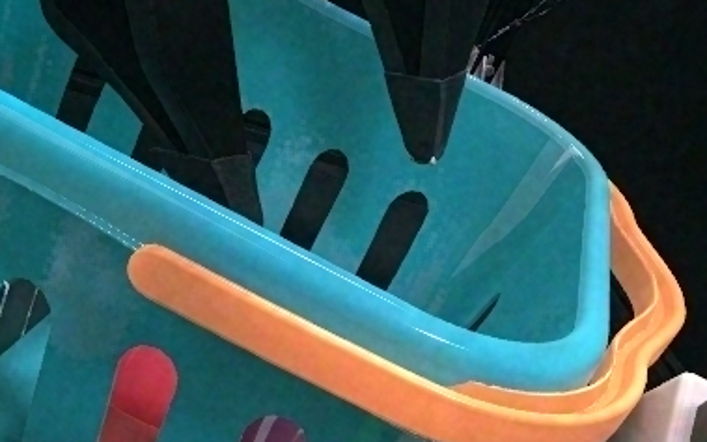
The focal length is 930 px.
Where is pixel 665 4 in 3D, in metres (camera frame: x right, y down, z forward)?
(0.187, -0.130, 0.559)

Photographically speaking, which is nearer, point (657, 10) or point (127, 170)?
point (127, 170)

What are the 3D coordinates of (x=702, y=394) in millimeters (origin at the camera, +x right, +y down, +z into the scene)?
(72, 36, 192)

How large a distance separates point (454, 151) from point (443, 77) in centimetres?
6.2

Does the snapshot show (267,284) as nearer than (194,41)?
Yes

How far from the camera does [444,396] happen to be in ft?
0.561

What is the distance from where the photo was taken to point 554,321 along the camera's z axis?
22.5 centimetres

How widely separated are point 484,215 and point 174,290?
0.175 m

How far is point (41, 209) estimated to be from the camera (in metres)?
0.198

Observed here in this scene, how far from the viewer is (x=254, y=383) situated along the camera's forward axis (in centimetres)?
20.4

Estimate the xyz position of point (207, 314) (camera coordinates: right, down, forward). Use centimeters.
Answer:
(-2.8, 1.8, 17.8)

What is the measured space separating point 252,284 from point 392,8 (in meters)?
0.137

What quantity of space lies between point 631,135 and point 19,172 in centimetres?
44.4

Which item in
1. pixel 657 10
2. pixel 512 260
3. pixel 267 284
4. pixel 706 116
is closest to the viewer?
pixel 267 284

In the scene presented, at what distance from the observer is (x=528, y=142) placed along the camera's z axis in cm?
32.5

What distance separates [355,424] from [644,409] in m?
0.064

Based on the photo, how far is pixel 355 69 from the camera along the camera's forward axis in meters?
0.334

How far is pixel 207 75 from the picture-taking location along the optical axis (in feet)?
0.704

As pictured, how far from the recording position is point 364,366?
17.2 centimetres

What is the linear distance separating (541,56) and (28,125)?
0.544 m

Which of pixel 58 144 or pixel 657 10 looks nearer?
pixel 58 144

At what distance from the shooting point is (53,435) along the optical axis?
0.237 m

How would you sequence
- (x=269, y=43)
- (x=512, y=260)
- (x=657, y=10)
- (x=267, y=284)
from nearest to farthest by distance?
(x=267, y=284), (x=512, y=260), (x=269, y=43), (x=657, y=10)
